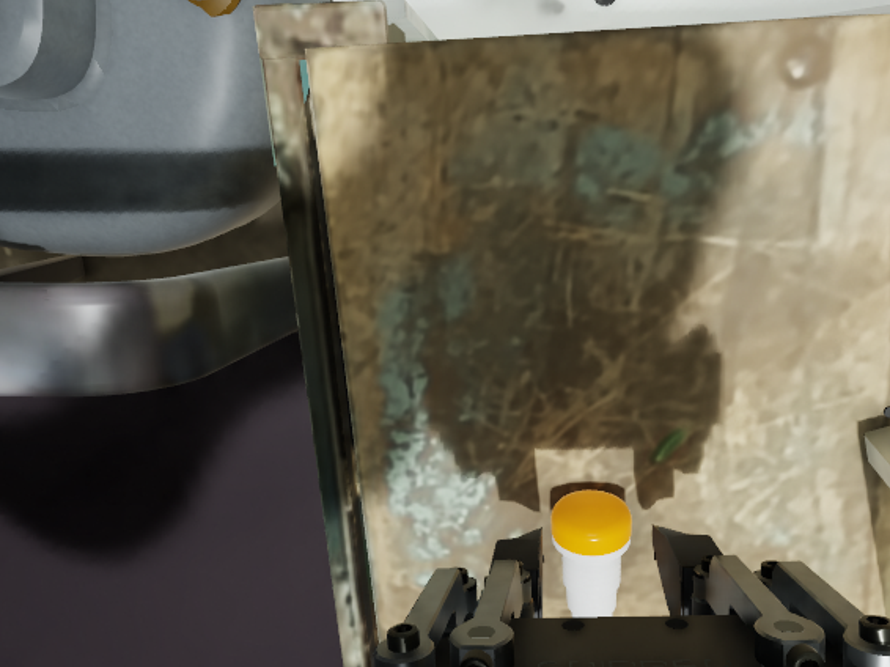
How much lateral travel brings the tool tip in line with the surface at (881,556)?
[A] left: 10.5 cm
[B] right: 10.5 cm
[B] right: 10.5 cm
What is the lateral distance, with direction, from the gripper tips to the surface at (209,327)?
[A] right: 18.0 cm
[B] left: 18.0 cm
[B] left: 18.0 cm
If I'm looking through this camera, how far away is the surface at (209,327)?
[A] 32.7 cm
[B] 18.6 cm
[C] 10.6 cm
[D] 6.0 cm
[A] 32.7 cm
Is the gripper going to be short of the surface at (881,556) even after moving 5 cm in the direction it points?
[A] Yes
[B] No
[B] No
